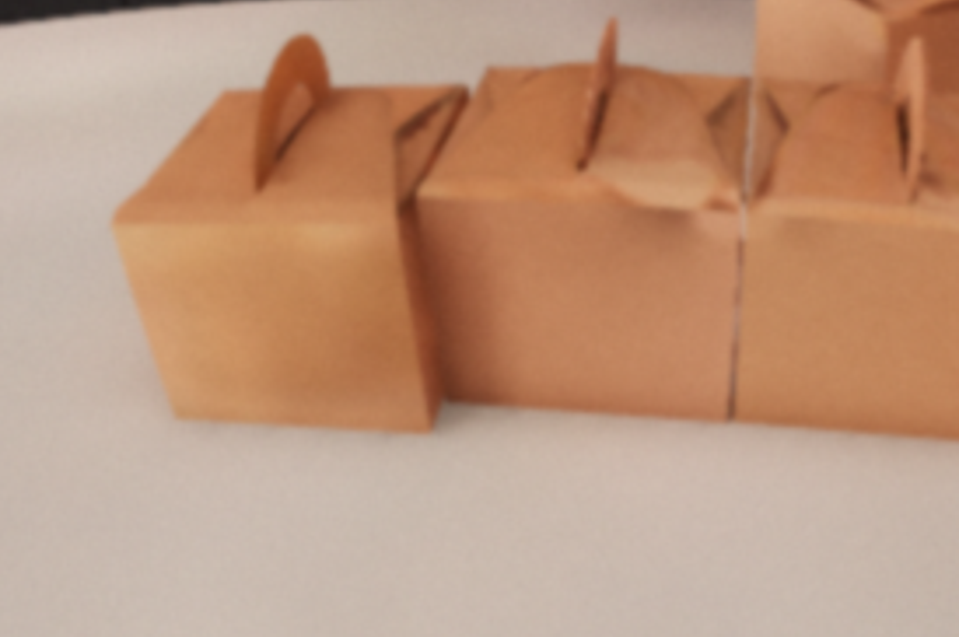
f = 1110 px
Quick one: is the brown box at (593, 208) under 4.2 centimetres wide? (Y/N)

N

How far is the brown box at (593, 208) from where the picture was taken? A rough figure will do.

31 centimetres

